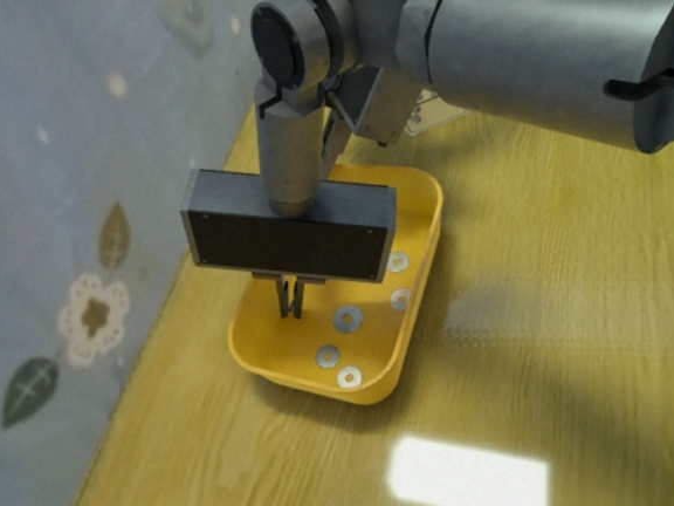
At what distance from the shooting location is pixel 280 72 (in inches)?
12.39

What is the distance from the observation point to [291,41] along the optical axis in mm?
293

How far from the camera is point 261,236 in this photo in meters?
0.429

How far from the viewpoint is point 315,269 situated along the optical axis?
46.4 centimetres

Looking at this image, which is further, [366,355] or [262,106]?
[366,355]

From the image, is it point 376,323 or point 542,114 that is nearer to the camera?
point 542,114

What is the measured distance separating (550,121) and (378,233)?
20.7 cm

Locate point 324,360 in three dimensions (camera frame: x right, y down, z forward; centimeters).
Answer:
(-1.2, 10.3, 53.7)

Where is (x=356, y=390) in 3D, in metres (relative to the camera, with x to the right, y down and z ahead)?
(0.015, 0.110, 0.448)

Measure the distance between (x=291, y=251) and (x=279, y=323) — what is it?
152 mm

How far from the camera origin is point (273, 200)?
40.4cm

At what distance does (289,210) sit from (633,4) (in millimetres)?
261

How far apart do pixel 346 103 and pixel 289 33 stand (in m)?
0.224

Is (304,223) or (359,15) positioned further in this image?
(304,223)

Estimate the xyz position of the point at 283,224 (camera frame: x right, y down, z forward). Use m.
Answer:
(-0.040, -0.021, 0.415)

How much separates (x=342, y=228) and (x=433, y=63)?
18.6 centimetres

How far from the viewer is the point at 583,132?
214 millimetres

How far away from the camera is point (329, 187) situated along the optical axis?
0.431m

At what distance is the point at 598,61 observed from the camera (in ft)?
0.627

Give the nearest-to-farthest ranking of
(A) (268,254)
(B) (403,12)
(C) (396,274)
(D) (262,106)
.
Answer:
1. (B) (403,12)
2. (D) (262,106)
3. (A) (268,254)
4. (C) (396,274)

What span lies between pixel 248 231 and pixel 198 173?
0.060 m

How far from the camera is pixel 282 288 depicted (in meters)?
0.516

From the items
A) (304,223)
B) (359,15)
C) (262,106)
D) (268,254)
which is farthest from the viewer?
(268,254)
